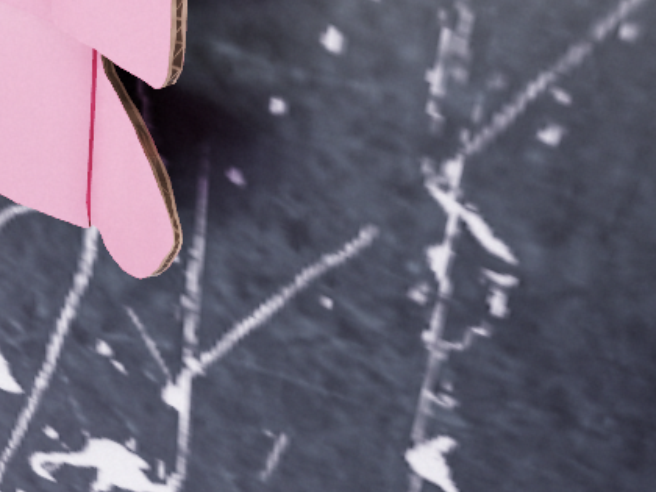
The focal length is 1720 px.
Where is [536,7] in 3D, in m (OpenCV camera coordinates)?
(0.016, -0.018, 0.132)

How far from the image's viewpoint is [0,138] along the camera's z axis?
0.546 feet

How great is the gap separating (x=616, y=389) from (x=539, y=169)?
2.5 centimetres

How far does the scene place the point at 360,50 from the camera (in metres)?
0.143

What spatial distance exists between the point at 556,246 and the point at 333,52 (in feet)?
0.083

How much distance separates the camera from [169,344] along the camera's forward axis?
0.183 metres

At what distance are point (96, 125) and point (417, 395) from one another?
4.1 centimetres

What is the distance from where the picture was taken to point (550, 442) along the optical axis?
0.542ft

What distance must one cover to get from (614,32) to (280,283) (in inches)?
1.97

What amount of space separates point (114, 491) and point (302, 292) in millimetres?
55

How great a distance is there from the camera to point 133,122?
14.8 cm

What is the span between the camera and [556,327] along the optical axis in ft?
0.506

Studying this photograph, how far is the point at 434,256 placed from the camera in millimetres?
155

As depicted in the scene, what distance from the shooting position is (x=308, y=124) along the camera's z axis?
15.1 cm

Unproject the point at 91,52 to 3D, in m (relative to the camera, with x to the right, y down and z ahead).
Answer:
(-0.021, -0.017, 0.154)

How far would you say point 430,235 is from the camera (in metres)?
0.154

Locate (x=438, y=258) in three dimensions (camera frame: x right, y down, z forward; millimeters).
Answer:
(10, 1, 155)
